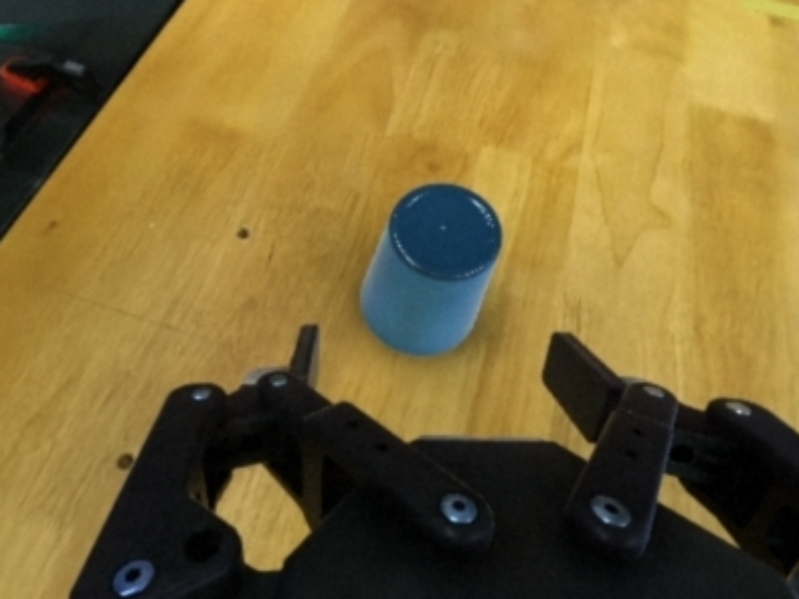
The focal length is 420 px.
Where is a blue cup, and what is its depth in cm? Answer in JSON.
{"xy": [462, 251], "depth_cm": 19.8}
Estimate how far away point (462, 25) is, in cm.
38.7
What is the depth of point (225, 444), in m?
0.105
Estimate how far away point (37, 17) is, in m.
0.423
